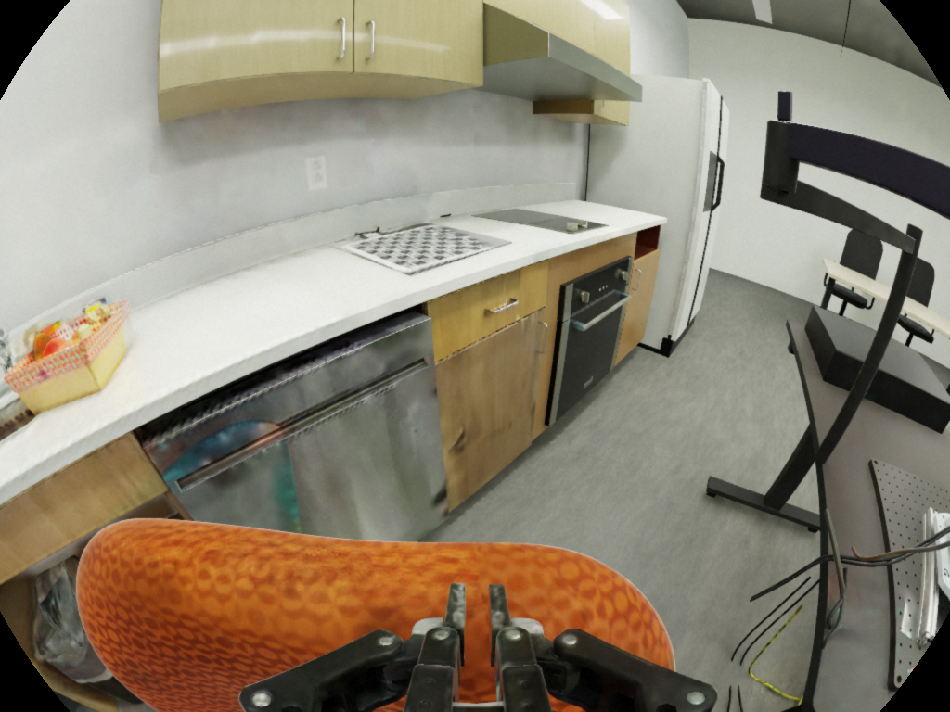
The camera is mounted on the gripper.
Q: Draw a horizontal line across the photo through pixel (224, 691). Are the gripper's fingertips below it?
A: No.
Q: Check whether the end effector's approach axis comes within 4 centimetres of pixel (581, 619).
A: No.
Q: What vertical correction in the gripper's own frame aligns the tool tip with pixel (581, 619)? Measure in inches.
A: Down 1.0 inches.
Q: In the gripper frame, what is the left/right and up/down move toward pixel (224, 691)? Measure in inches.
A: Left 7.5 inches, down 5.6 inches.
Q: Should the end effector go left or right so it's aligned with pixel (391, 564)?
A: Left.
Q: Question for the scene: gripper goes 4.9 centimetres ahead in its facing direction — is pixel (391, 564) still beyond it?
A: No.
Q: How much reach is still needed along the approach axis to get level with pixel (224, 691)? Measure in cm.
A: Roughly 1.9 centimetres.
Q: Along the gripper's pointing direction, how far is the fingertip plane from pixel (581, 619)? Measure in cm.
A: Roughly 1.1 centimetres.
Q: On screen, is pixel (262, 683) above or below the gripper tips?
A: Below.
